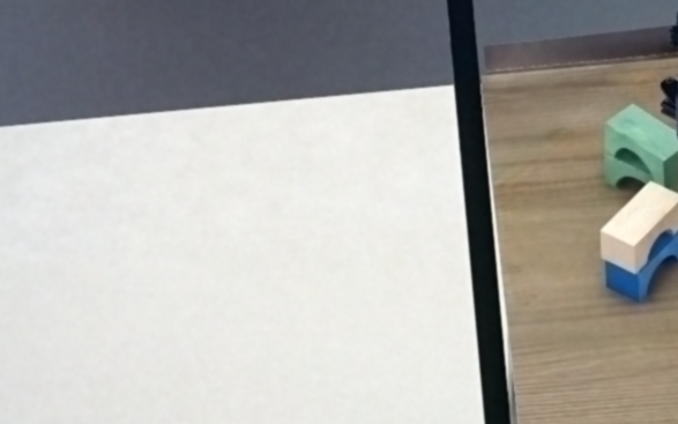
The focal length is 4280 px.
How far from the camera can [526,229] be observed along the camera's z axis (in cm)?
312.6

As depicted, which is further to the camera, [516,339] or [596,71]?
[596,71]

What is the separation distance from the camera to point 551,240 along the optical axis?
3115mm

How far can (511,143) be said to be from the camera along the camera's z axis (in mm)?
3193

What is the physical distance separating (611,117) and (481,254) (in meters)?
0.15

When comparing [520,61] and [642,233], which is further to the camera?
[520,61]

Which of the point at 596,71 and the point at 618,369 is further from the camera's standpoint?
the point at 596,71

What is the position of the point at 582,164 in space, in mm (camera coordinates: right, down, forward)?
(181, -35, 3170)

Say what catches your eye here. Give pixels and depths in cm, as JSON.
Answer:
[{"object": "blue arch block", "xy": [672, 246], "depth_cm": 307.0}, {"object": "natural wood arch block", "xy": [655, 208], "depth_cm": 304.7}]

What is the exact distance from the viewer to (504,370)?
3.27 m

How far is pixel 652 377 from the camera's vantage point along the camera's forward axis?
3010mm

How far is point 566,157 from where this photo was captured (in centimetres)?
317.7

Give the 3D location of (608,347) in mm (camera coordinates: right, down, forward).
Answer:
(191, 96, 3034)

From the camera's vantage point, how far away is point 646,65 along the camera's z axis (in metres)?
3.24

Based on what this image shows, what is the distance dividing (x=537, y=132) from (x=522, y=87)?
5.2 cm

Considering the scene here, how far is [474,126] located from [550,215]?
0.449 ft

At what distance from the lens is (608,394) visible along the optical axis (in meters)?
3.00

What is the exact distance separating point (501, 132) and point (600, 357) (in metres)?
0.25
